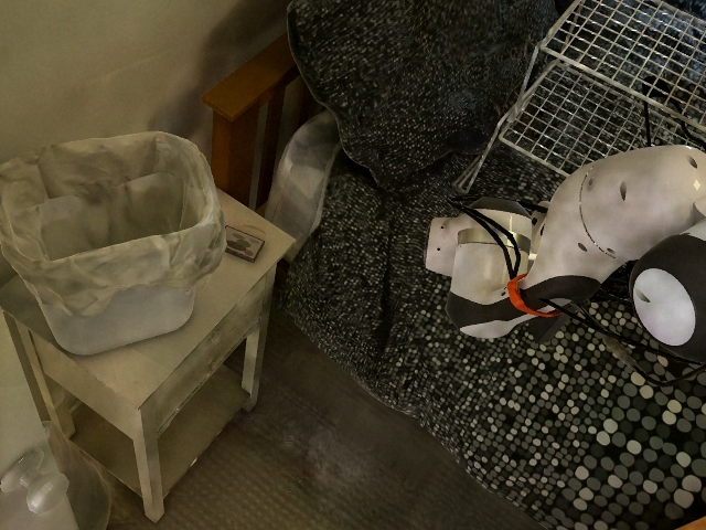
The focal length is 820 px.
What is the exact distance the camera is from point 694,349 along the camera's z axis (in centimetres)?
68.0

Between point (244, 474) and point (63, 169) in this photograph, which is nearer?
point (63, 169)

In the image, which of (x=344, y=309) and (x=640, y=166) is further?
(x=344, y=309)

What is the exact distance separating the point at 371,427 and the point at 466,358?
2.193 feet

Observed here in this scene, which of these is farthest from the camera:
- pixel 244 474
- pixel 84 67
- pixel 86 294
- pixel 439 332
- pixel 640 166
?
pixel 244 474

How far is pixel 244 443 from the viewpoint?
1908 millimetres

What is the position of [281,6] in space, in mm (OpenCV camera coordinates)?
(-137, -496, 1568)

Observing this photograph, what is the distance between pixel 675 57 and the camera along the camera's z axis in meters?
1.769

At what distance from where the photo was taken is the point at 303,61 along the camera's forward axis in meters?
1.284

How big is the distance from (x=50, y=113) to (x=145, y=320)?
12.81 inches

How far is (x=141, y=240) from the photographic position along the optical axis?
1.015 metres

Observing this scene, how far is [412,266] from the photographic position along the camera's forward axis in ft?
4.612

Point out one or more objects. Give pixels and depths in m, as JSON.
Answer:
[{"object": "white wire rack", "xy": [552, 167], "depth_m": 1.320}, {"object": "white bin", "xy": [136, 202], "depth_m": 1.201}, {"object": "bedside cabinet", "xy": [140, 399], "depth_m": 1.212}]

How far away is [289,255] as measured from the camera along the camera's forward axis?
155.6 centimetres

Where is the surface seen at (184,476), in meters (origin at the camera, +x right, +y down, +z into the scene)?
(-0.379, 0.476, 1.842)

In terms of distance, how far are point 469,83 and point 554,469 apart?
0.687m

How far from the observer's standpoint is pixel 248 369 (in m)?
1.781

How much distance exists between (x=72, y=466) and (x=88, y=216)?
1.631ft
